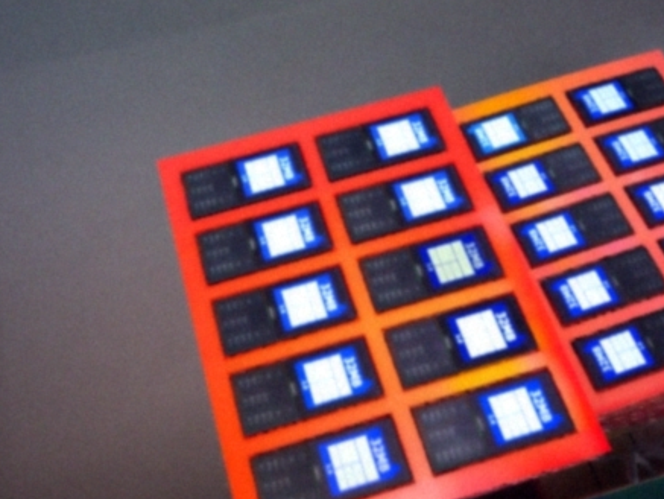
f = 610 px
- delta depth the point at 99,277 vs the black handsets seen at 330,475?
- about 0.98 meters
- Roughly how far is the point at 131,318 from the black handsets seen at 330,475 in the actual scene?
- about 1.06 meters
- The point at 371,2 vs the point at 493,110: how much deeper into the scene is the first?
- about 1.09 meters
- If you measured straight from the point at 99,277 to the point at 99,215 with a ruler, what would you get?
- about 0.18 meters
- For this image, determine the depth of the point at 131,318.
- about 1.47 meters
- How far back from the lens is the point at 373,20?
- about 1.87 meters
